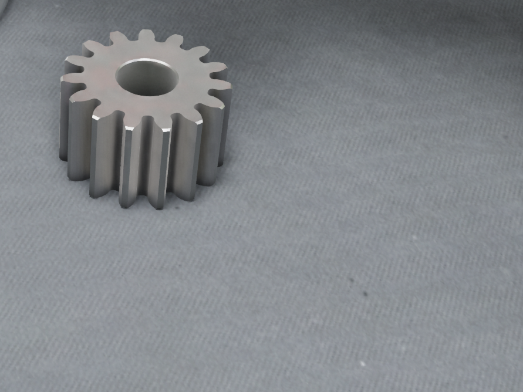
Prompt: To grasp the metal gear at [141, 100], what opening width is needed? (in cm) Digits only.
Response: 4.2

